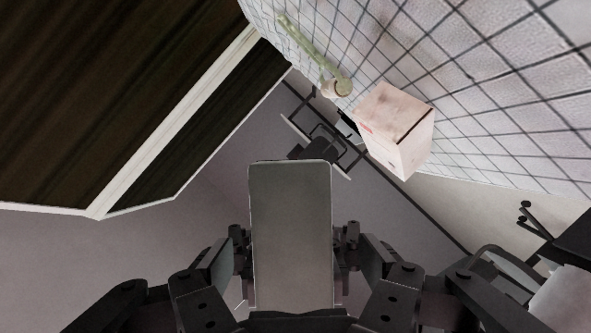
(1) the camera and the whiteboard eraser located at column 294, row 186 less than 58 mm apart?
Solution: no
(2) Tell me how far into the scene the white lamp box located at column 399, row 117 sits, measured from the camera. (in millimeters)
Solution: 375 mm
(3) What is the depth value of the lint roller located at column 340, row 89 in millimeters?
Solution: 511 mm
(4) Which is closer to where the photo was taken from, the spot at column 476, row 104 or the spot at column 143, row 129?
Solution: the spot at column 476, row 104
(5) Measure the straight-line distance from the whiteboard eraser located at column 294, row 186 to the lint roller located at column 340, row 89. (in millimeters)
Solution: 419 mm
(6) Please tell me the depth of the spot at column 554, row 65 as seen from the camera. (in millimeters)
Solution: 187 mm
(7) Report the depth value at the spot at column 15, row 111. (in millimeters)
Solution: 697 mm
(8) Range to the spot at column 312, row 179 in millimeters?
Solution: 140 mm
